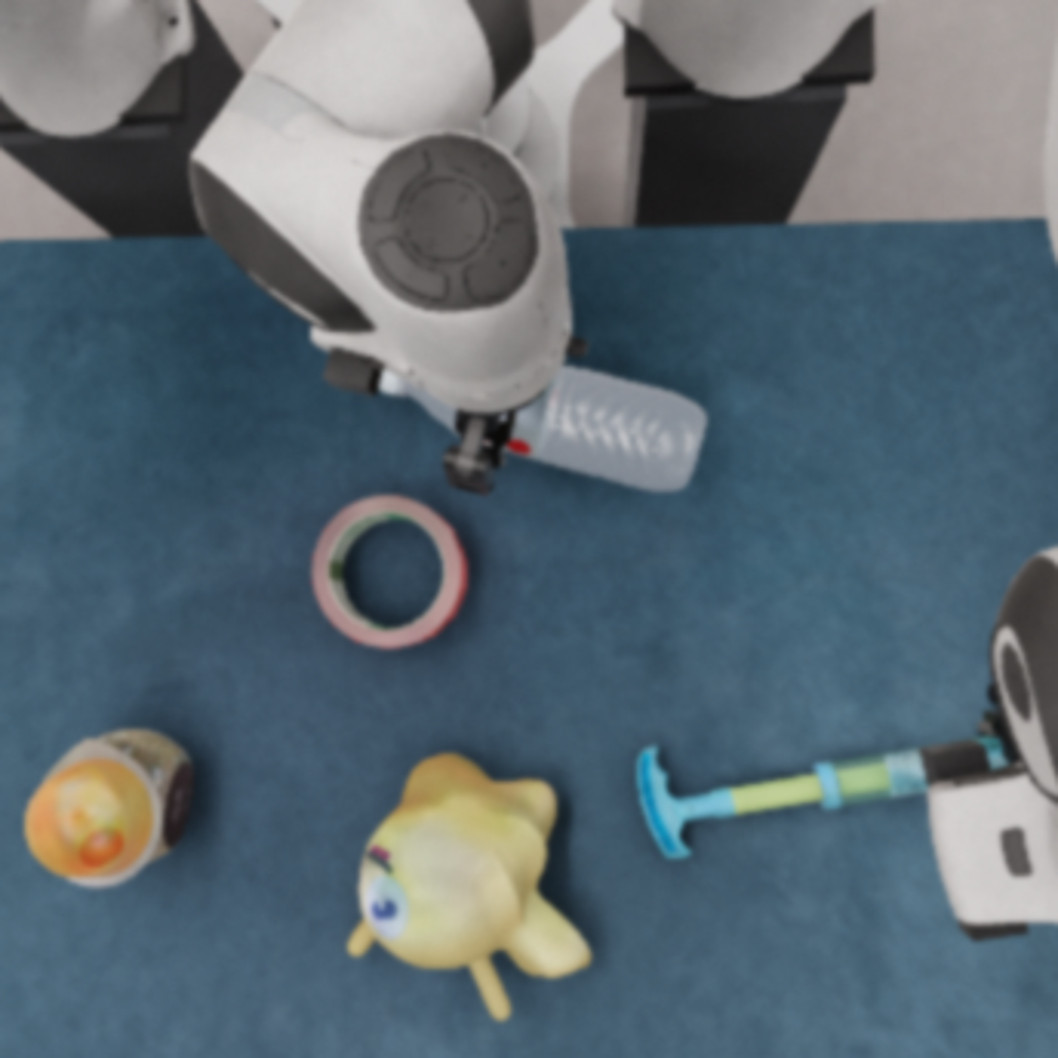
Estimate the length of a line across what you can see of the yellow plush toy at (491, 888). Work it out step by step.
Actual size ≈ 14.4 cm
Endpoints: (372, 835), (571, 924)
Size in pixels = √((571 − 372)² + (924 − 835)²) = 218 px
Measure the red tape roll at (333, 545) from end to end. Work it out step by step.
Actual size ≈ 10.6 cm
Endpoints: (390, 495), (390, 648)
Size in pixels = 648 − 495 = 153 px
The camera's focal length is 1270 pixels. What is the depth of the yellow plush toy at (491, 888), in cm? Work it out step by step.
Distance = focal length × actual size / size in pixels = 1270 × 14.4 / 218 = 83.9 cm
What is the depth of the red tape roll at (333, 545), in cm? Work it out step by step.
Distance = focal length × actual size / size in pixels = 1270 × 10.6 / 153 = 88.0 cm
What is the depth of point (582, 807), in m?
0.894
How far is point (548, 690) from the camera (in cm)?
90.3
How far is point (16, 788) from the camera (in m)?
0.960
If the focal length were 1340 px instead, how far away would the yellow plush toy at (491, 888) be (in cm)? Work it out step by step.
Distance = focal length × actual size / size in pixels = 1340 × 14.4 / 218 = 88.5 cm
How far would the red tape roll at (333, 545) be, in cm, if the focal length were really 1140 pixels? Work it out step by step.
Distance = focal length × actual size / size in pixels = 1140 × 10.6 / 153 = 79.0 cm
